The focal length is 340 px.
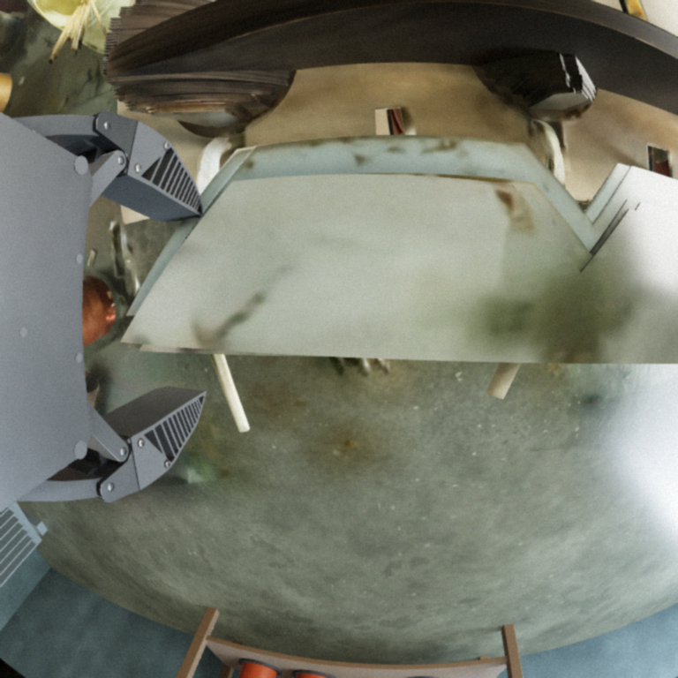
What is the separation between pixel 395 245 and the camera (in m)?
0.140

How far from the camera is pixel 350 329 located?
15.0 cm

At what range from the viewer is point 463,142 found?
132 mm

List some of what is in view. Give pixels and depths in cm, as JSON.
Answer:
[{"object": "dark stepped block", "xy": [531, 79], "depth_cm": 12.4}, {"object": "grey metal sheet", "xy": [362, 297], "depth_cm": 14.6}]

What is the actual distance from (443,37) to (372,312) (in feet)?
0.469

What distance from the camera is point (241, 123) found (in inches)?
7.23

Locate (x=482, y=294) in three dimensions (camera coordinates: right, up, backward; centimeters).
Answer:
(6.2, 1.9, -14.0)

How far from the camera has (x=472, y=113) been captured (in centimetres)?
16.2

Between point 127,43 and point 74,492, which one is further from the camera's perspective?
point 127,43

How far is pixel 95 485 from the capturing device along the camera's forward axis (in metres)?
0.084

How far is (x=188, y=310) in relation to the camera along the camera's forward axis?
0.159 meters

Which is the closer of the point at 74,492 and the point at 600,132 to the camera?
the point at 74,492

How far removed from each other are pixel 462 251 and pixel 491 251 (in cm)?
1.4

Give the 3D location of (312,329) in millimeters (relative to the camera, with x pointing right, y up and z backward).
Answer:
(-12, 4, -152)

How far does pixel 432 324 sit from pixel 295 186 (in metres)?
0.085

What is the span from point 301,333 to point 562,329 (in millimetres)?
123

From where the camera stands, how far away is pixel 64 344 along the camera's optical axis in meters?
0.063

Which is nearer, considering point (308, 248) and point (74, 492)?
point (74, 492)
